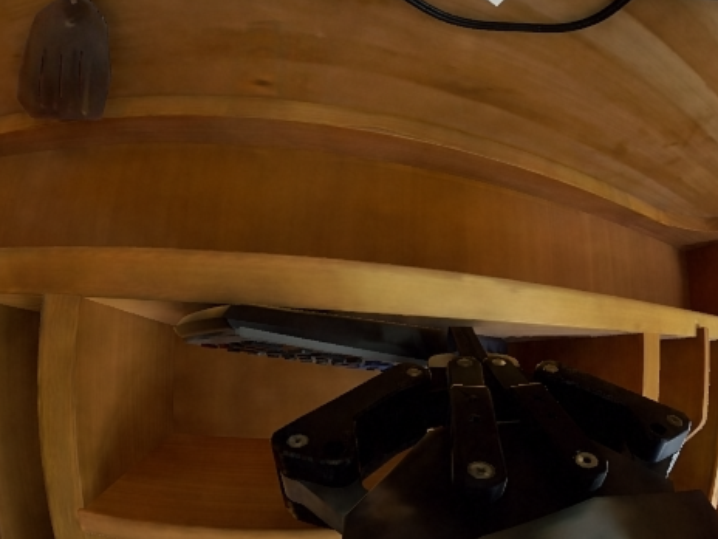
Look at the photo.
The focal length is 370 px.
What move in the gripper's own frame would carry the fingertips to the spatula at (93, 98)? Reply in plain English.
21.0 centimeters to the left, 14.5 centimeters up and 2.3 centimeters forward from the fingertips.

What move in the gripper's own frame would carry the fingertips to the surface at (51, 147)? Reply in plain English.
31.3 centimeters to the left, 13.7 centimeters up and 7.3 centimeters forward from the fingertips.

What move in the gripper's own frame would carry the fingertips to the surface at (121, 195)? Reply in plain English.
23.3 centimeters to the left, 8.2 centimeters up and 7.7 centimeters forward from the fingertips.

